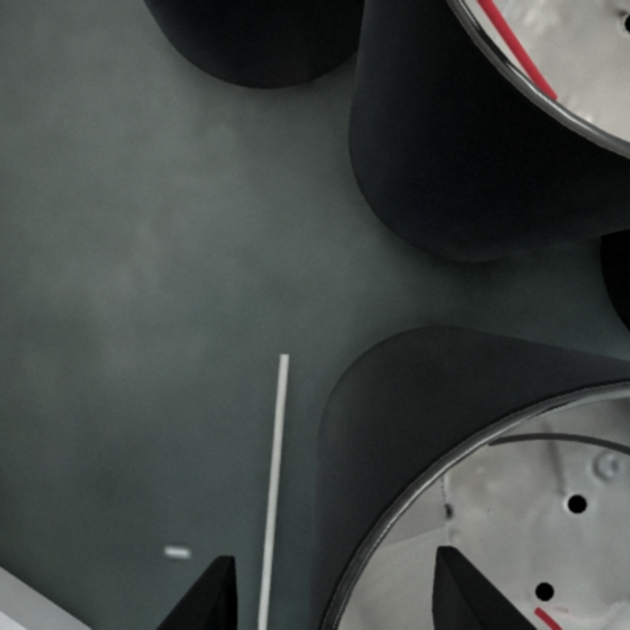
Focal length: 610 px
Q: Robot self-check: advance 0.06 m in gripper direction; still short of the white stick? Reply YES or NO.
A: YES
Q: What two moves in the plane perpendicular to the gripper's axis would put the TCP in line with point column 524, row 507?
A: It's 0.053 m right and 0.028 m down.
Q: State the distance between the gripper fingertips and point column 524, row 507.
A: Something like 0.080 m.
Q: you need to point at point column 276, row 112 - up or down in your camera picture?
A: Shift up.
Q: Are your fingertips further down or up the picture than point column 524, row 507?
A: The fingertips are further down in the picture.
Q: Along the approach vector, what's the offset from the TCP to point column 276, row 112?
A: Around 0.165 m forward.
